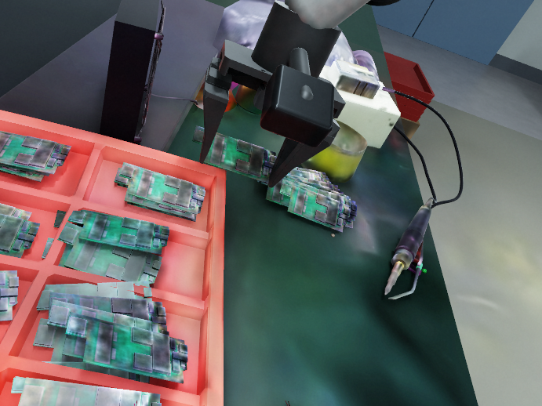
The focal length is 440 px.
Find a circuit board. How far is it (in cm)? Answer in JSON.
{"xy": [120, 353], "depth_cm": 28.5}
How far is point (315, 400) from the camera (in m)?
0.337
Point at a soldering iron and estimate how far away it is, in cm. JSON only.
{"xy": [412, 237], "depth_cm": 49.4}
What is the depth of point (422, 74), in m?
2.049
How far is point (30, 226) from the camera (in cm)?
35.2
